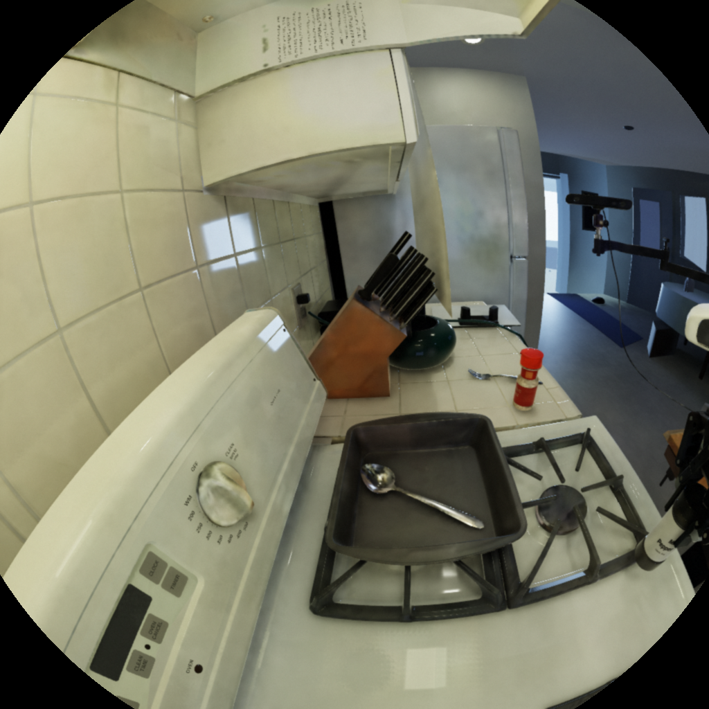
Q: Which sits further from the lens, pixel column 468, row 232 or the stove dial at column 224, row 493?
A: Pixel column 468, row 232.
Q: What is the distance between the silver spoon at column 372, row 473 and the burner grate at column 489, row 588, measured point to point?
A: 226mm.
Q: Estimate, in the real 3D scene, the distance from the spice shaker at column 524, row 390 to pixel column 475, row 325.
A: 432mm.
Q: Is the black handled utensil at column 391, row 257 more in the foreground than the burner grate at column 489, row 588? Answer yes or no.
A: No.
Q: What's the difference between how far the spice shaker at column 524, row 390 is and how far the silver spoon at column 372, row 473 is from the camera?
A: 84mm.
